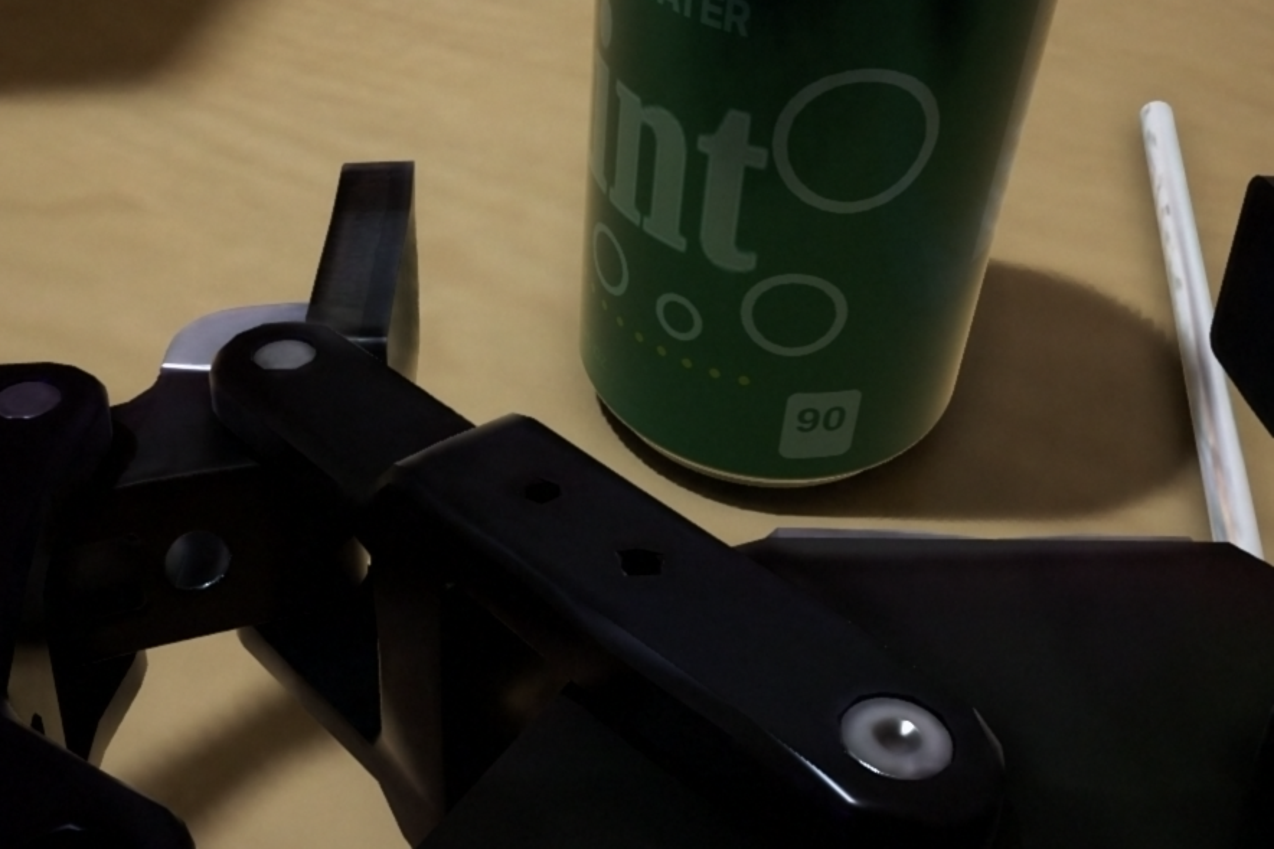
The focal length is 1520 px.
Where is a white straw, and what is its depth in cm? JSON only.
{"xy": [1195, 352], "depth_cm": 23.2}
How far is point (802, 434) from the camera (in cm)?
20.2
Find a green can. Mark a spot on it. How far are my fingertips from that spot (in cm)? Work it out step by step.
Where the fingertips would meet: pixel (799, 202), depth ≈ 17.4 cm
Green can: pixel (774, 345), depth ≈ 19.2 cm
Ahead = object depth - fingertip depth = 19.2 - 17.4 = 1.8 cm
Right of the fingertips ≈ 0.0 cm
Down from the fingertips ≈ 1.7 cm
Straight-line distance = √(ahead² + right² + down²) = √(1.8² + 0.0² + 1.7²) = 2.5 cm
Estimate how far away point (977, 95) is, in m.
0.173
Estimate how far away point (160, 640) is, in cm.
11.7
